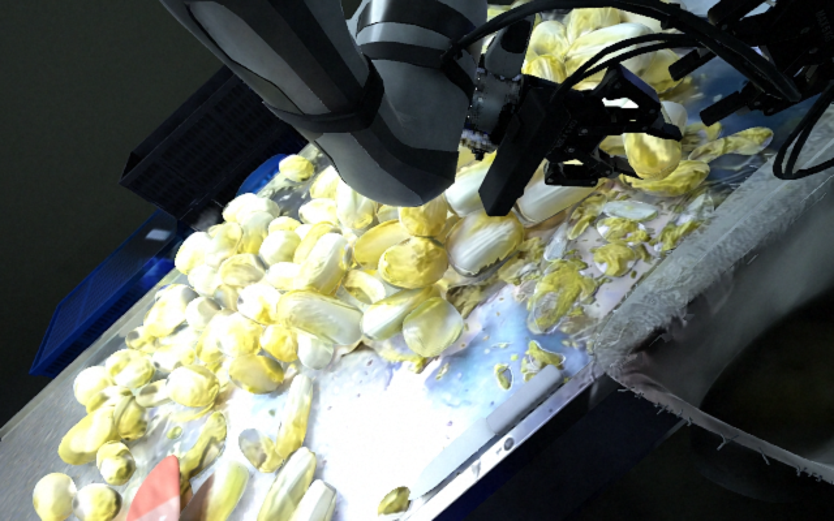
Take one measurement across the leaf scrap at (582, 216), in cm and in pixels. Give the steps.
Real size ≈ 7.7 cm
Edge pixels: (566, 233), (604, 195)
Apparent size = √((604 - 566)² + (233 - 195)²) = 54 px
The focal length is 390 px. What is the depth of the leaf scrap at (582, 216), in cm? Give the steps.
Depth = focal length · real size / apparent size = 390 · 7.7 / 54 = 55.6 cm
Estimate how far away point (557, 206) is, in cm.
57.8
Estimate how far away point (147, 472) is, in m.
0.795
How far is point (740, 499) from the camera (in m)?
0.908
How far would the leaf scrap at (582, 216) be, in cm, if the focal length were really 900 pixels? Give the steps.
Depth = focal length · real size / apparent size = 900 · 7.7 / 54 = 128.3 cm
